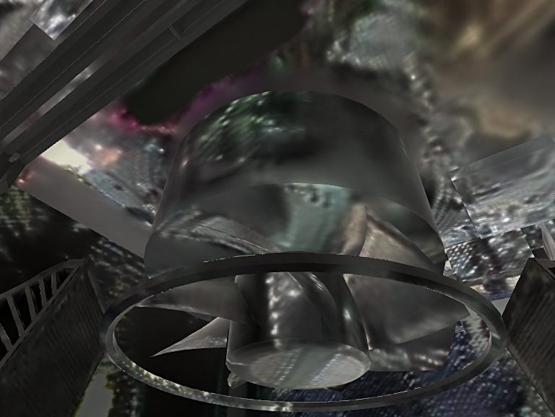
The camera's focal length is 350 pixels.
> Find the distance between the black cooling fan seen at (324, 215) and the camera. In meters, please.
0.081 m
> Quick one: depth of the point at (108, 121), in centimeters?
10.5 cm
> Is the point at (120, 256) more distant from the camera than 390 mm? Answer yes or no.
No
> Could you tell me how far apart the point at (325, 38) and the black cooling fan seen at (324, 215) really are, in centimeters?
4.4 cm
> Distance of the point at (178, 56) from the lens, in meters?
0.089 m
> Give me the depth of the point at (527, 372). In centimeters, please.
8.5 cm
